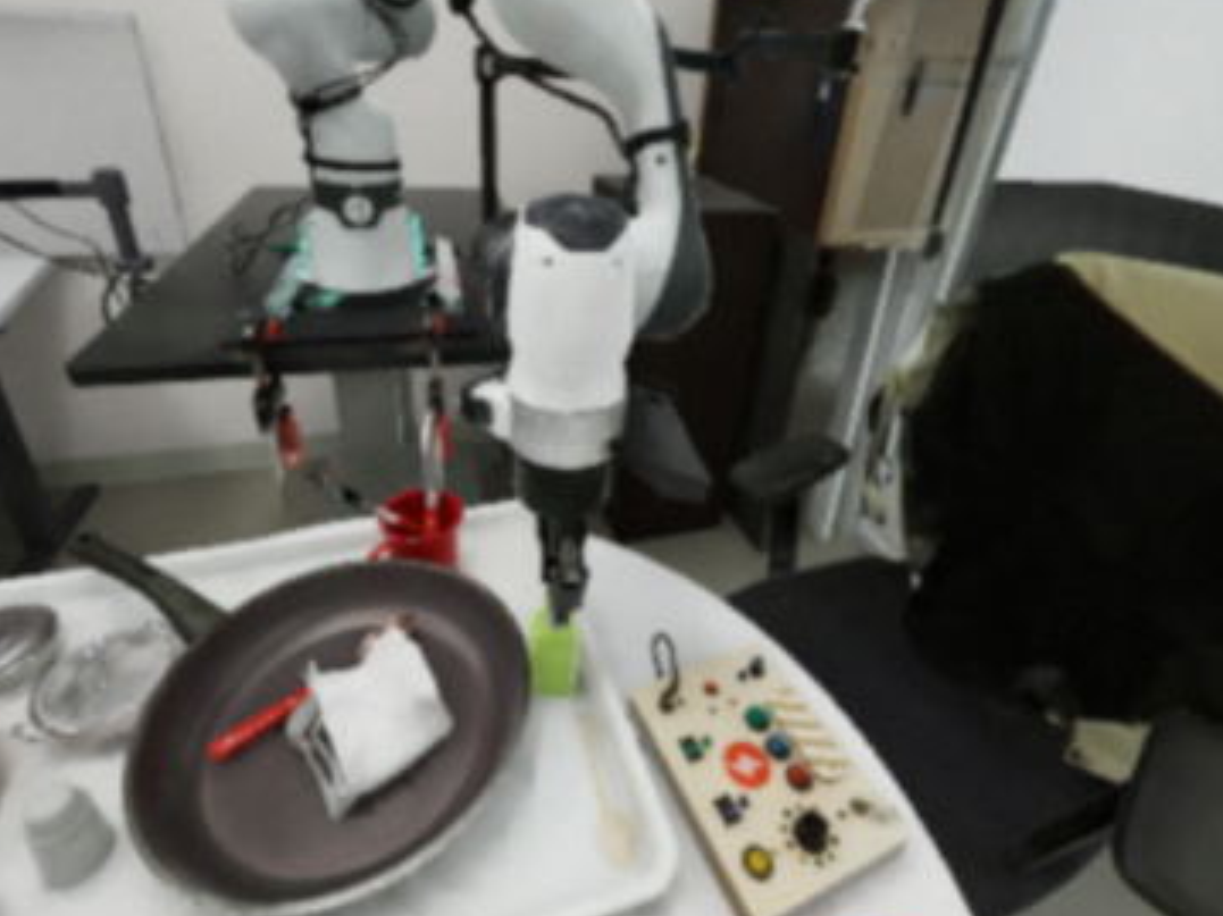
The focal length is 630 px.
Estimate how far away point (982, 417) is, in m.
1.014
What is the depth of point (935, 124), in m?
1.342
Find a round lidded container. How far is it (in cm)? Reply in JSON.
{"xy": [100, 669], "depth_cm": 54.8}
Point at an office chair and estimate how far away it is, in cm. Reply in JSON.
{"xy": [1081, 611], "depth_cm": 86.7}
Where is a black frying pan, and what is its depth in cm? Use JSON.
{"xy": [229, 846], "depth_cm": 47.4}
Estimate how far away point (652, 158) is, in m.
0.498
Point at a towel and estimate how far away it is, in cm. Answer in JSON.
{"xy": [400, 686], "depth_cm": 53.4}
